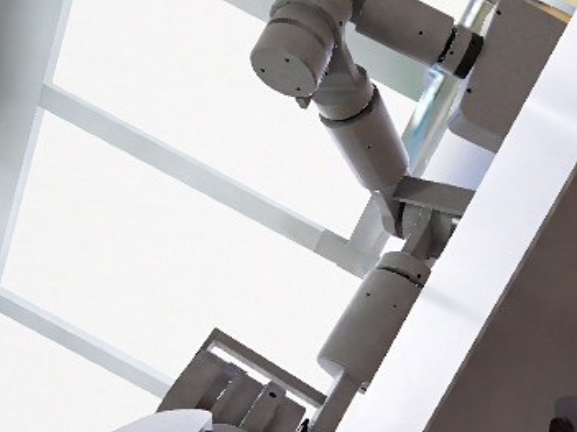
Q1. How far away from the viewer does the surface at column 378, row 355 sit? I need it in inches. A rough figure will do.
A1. Close to 25 inches.

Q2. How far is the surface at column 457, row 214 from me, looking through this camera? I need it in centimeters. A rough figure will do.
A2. 68 centimeters.

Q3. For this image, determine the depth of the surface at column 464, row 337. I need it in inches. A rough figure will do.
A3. The depth is 5 inches.

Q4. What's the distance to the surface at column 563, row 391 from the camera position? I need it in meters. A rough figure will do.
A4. The depth is 0.23 meters.

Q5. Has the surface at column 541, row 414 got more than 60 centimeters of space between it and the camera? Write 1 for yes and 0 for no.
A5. 0

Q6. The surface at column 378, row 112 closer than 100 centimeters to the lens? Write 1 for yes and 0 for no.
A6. 1

